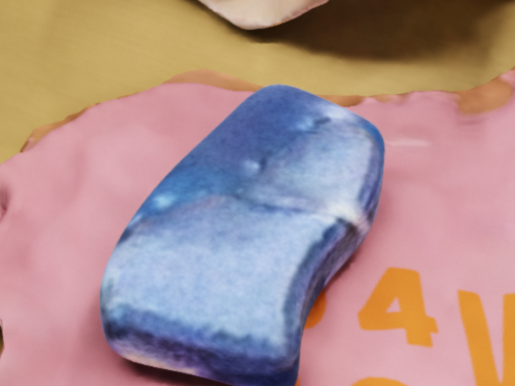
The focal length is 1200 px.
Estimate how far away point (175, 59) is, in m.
0.544
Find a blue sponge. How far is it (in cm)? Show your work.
Position in the image: (291, 165)
Edges: (150, 192), (330, 279)
Size in pixels = sqrt((330 - 150)^2 + (279 - 192)^2) = 200 px
Actual size ≈ 6.9 cm
Depth = focal length * actual size / size in pixels = 1200 * 6.9 / 200 = 41.4 cm
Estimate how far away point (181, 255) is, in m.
0.396
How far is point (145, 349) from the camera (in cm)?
38.6
